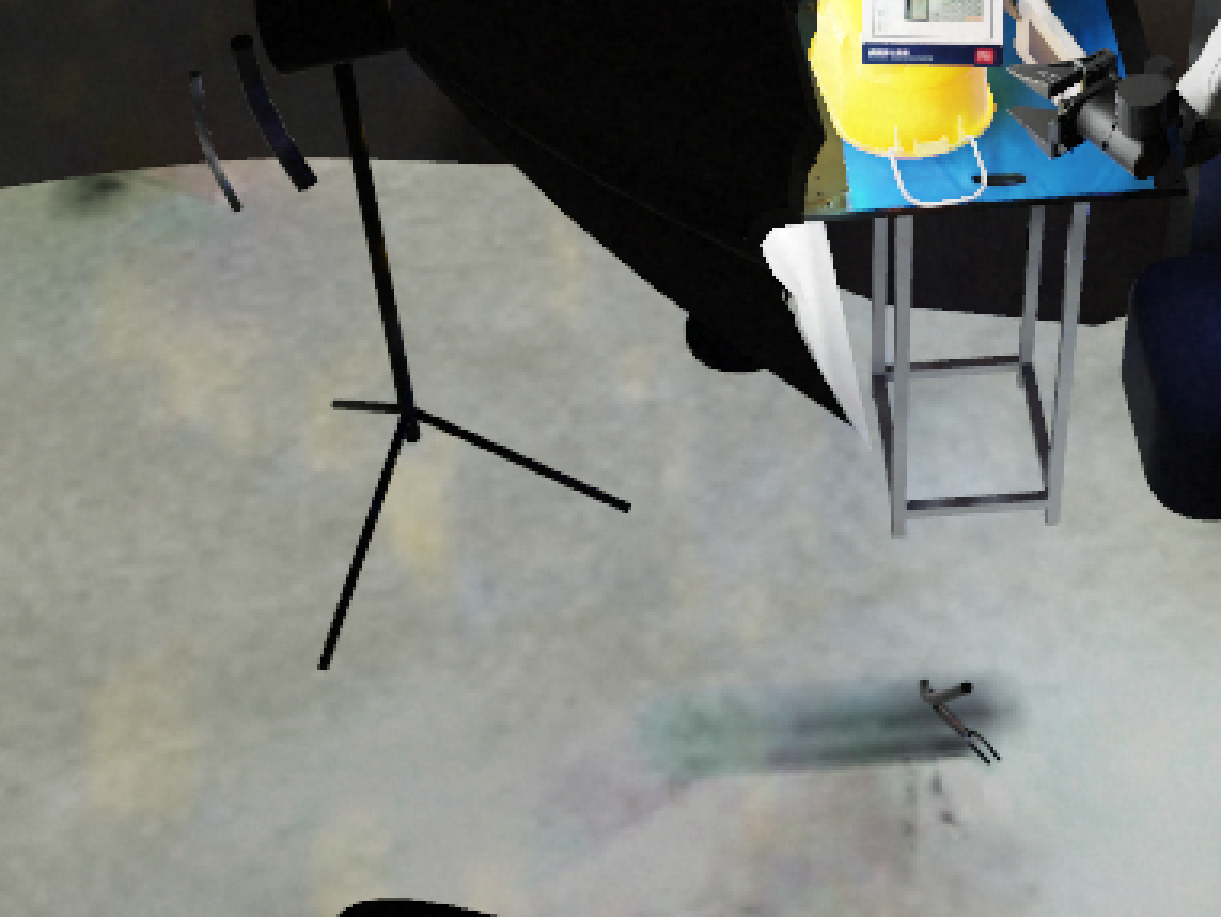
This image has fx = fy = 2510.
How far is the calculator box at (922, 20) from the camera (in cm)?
308.0
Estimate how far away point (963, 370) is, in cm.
388.9
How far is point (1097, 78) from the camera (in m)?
2.994
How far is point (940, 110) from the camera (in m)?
3.150
